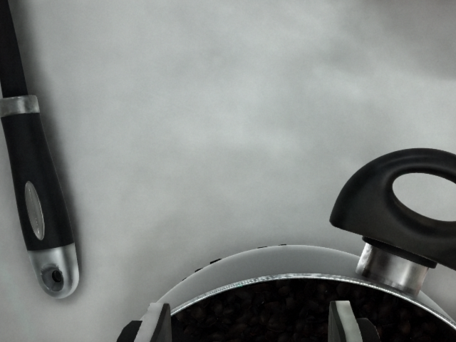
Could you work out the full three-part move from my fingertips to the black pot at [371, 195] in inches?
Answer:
right by 2 inches; up by 1 inch; forward by 3 inches
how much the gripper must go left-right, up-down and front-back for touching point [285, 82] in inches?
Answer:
right by 1 inch; up by 2 inches; forward by 8 inches
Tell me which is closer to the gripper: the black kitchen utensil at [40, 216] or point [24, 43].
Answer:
the black kitchen utensil
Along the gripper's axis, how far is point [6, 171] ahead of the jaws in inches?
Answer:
7 inches
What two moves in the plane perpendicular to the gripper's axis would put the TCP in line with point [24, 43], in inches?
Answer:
left by 6 inches; up by 3 inches
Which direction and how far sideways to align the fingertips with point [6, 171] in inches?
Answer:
left by 6 inches
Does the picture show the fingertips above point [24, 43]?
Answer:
no
